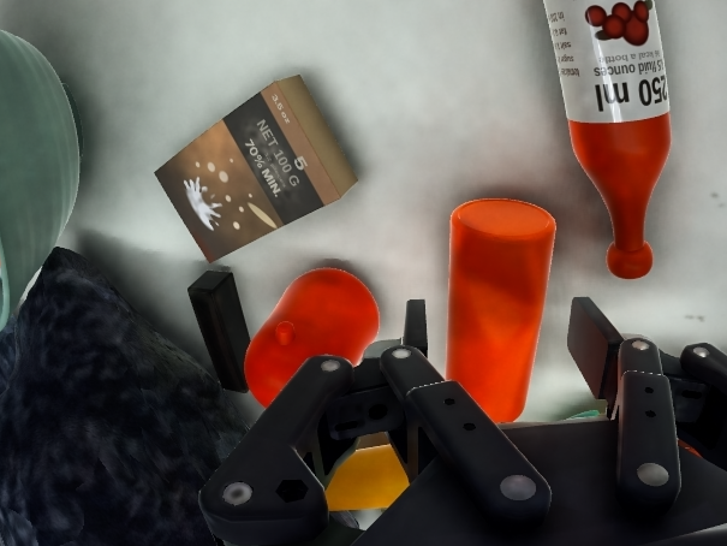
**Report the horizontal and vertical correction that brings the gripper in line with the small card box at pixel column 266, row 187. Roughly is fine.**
9 centimetres to the left and 5 centimetres up.

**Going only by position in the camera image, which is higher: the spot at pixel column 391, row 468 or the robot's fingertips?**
In the camera image, the robot's fingertips appear higher than the spot at pixel column 391, row 468.

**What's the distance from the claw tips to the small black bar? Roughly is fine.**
13 centimetres.

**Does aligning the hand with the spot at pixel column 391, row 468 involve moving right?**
No.

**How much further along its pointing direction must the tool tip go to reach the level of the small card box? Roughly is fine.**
1 centimetre.

